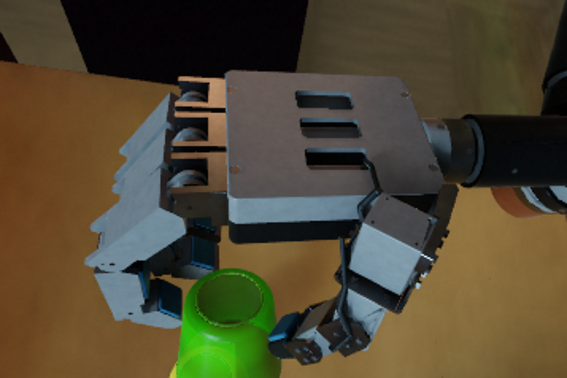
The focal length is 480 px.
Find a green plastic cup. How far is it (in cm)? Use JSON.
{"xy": [239, 350], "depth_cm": 29.8}
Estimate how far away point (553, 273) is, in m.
0.609
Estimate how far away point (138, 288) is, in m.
0.275
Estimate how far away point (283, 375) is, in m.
0.485
